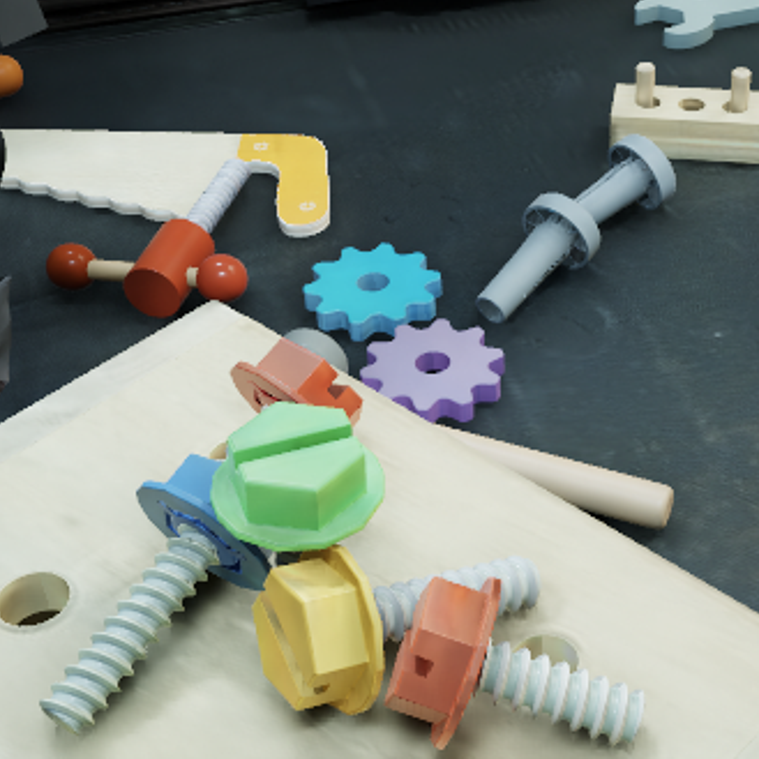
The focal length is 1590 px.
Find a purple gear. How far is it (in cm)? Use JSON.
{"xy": [462, 363], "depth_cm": 59.1}
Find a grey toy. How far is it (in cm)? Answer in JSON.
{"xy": [561, 231], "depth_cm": 63.6}
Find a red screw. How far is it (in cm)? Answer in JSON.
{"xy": [441, 660], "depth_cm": 29.1}
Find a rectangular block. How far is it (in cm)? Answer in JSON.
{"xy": [679, 116], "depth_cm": 71.1}
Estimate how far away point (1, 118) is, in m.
0.757
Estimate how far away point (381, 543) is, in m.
0.351
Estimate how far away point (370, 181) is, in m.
0.710
